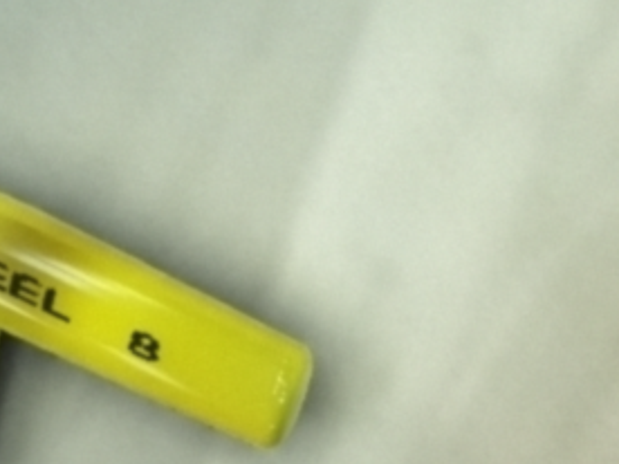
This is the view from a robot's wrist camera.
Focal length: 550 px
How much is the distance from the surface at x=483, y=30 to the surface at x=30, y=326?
~0.098 metres
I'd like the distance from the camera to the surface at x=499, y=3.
~0.111 metres
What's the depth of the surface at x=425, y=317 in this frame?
~0.110 metres
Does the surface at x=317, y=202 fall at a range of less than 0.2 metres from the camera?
Yes
